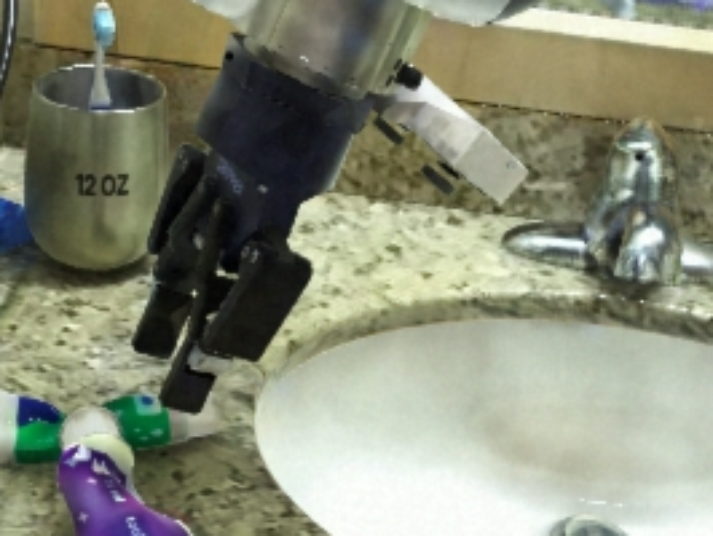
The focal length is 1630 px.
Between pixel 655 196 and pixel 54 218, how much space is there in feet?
1.232

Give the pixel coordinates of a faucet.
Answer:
(617,229)

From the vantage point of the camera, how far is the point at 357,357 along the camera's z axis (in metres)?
1.020

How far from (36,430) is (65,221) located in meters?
0.188

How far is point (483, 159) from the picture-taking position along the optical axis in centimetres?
75.2

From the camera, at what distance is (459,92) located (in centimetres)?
109.9

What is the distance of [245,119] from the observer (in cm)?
73.7

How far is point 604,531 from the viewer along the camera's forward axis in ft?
3.457

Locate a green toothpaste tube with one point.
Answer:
[14,416]

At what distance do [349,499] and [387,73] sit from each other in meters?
0.355

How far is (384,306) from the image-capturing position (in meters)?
1.000

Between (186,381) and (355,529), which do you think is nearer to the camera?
(186,381)

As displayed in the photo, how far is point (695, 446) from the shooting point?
3.569ft

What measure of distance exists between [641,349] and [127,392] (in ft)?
1.196

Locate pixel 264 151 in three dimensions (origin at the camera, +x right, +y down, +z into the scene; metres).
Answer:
(-0.042, -0.053, 0.739)

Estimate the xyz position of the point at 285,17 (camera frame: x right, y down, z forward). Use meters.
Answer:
(-0.031, -0.109, 0.715)

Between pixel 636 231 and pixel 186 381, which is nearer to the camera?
pixel 186 381

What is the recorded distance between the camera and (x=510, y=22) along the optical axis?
107.6cm
